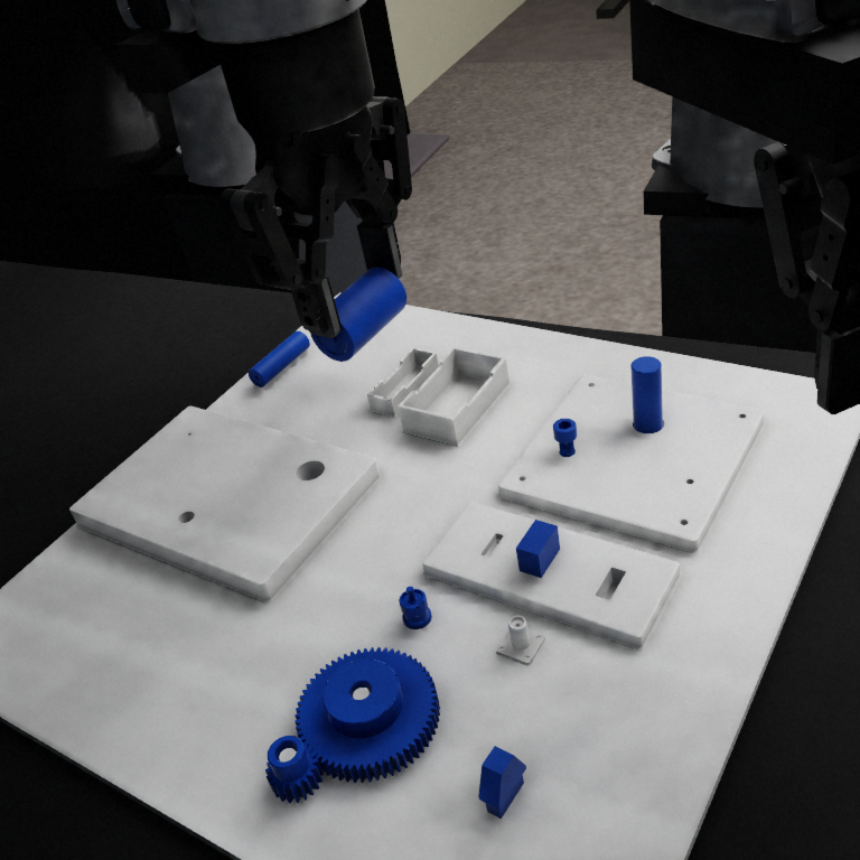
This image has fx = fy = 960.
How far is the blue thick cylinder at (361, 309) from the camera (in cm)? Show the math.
Actual size ≈ 6.6 cm
Endpoints: (320, 349), (397, 277)
Apparent size = sqrt((397 - 320)^2 + (349 - 277)^2) = 105 px
Depth = focal length * actual size / apparent size = 960 * 6.6 / 105 = 60.3 cm
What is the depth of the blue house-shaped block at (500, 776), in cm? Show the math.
Actual size ≈ 2.2 cm
Endpoints: (484, 802), (514, 756)
Apparent size = sqrt((514 - 484)^2 + (802 - 756)^2) = 55 px
Depth = focal length * actual size / apparent size = 960 * 2.2 / 55 = 38.4 cm
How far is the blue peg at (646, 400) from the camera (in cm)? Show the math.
Actual size ≈ 4.4 cm
Endpoints: (645, 356), (647, 433)
Apparent size = sqrt((647 - 645)^2 + (433 - 356)^2) = 77 px
Depth = focal length * actual size / apparent size = 960 * 4.4 / 77 = 54.9 cm
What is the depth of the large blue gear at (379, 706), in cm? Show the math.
Actual size ≈ 6.0 cm
Endpoints: (315, 752), (428, 672)
Apparent size = sqrt((428 - 315)^2 + (752 - 672)^2) = 138 px
Depth = focal length * actual size / apparent size = 960 * 6.0 / 138 = 41.7 cm
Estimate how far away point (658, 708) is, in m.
0.406
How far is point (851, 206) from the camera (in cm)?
32.3
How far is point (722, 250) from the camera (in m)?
0.751
